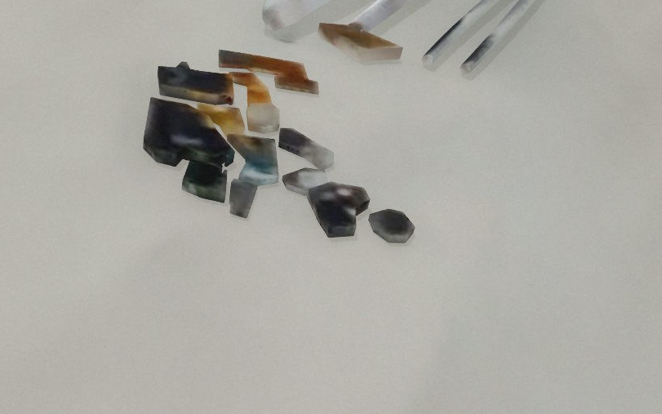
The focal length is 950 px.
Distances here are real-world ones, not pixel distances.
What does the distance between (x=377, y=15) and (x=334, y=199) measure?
0.263 feet

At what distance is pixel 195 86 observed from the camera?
248 millimetres

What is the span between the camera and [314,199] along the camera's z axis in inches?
8.89

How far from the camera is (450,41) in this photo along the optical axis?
0.933 feet

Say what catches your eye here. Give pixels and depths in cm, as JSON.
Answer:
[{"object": "grey tweezers", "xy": [459, 27], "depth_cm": 29.0}, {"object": "small dark component", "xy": [200, 182], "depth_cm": 22.3}]

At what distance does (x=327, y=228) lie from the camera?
221 millimetres

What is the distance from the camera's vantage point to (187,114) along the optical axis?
23.8 centimetres

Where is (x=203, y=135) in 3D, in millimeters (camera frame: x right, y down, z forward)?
(-31, -18, 234)

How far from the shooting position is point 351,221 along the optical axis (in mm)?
223

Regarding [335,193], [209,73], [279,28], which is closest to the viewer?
[335,193]

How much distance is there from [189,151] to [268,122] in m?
0.025

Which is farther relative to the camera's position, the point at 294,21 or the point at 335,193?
the point at 294,21

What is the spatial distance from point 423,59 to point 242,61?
2.12 inches

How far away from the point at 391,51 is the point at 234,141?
0.064 metres

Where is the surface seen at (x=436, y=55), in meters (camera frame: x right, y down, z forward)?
(0.031, -0.045, 0.278)

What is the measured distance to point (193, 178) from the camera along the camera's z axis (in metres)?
0.223

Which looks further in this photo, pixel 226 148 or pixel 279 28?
pixel 279 28

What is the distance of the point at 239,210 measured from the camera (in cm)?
22.1
